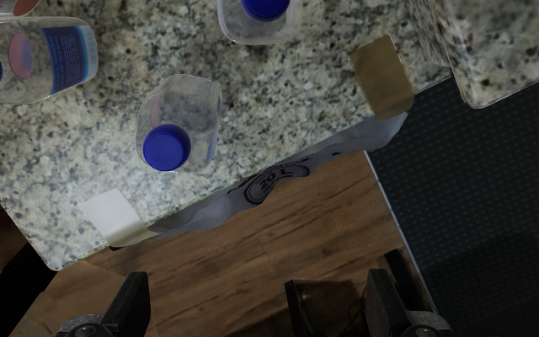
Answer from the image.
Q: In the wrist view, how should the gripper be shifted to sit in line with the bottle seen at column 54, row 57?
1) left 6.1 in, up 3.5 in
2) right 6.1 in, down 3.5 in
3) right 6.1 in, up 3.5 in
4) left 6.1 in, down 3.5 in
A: 1
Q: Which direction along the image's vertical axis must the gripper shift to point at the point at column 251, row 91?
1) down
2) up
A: 2
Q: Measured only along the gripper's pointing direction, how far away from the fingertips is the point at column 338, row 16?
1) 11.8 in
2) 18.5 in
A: 1
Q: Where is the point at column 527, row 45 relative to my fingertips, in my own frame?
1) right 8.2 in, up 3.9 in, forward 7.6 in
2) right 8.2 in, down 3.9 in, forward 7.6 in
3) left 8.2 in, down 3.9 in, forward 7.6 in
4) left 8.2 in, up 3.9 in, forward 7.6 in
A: 1
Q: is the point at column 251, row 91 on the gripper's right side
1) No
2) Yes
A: 1
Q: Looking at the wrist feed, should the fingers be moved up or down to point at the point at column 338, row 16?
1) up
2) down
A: 1
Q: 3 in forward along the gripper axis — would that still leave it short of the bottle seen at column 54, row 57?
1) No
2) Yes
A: 2
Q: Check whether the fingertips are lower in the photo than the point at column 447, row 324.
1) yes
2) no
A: 2
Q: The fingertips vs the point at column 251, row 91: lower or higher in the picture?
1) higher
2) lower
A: 2
